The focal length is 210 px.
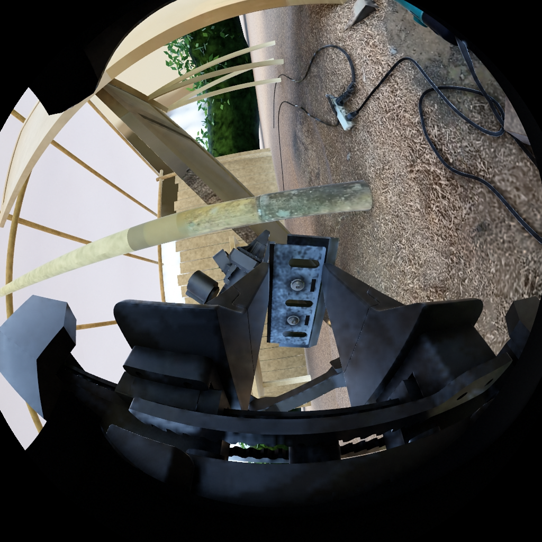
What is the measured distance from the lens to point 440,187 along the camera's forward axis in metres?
0.244

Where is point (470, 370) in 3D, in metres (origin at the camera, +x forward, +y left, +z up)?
(0.025, -0.041, -0.020)

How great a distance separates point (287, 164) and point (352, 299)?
1.998 meters

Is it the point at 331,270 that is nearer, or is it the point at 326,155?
the point at 331,270

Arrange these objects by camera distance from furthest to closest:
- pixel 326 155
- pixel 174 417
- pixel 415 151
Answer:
pixel 326 155 → pixel 415 151 → pixel 174 417

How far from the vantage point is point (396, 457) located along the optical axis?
14 millimetres

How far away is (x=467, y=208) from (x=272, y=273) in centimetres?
31.2

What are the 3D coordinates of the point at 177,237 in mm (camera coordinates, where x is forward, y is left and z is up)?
(518, 251, 90)

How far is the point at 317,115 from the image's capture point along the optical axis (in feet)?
2.078

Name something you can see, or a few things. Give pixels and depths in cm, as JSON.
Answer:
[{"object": "round wooden pole", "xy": [302, 199], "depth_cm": 48.6}, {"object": "black cord", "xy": [382, 79], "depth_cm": 23.8}, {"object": "white power strip", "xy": [346, 110], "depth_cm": 41.5}]

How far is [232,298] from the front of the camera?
0.068m

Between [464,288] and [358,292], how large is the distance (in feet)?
1.086

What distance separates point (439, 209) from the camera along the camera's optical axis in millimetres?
264

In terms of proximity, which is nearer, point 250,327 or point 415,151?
point 250,327

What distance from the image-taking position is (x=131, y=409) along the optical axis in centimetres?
2.8

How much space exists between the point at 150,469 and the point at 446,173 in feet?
1.284

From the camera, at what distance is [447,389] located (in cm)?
2.7

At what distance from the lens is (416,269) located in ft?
1.248
